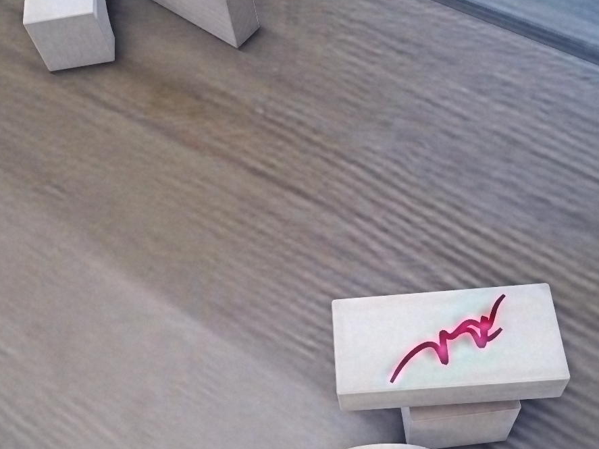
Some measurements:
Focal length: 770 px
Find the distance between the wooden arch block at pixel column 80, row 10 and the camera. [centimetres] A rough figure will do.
32 cm
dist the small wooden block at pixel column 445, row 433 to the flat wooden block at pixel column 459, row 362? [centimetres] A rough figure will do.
3 cm
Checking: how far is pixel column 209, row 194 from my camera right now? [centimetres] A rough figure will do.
30 cm
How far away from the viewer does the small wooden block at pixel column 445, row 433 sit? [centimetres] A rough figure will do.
22 cm
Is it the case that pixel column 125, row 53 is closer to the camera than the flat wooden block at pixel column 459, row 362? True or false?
False
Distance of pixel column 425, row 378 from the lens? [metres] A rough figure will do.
0.20 m
